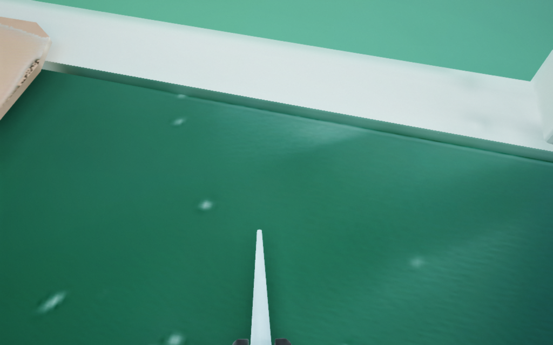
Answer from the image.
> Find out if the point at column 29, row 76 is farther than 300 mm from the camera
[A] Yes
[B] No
B
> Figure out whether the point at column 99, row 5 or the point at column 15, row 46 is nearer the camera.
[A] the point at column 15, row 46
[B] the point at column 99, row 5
A
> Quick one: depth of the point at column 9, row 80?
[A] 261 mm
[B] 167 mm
B
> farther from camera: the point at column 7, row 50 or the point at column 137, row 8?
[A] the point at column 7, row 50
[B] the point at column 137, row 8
B
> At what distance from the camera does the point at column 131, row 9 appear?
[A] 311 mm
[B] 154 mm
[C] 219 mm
C
